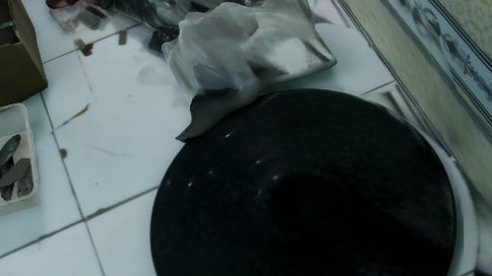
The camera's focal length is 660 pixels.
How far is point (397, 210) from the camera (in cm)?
88.0
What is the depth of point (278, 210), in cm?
87.8
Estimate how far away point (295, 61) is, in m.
1.000
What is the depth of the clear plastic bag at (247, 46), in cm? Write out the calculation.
Physical span ~ 23.7 cm
Opposite edges: (177, 83), (312, 13)
Apparent span = sqrt((312 - 177)**2 + (83 - 13)**2) = 152 px
Distance from the camera = focal length * physical span / apparent span = 660 * 23.7 / 152 = 102.9 cm
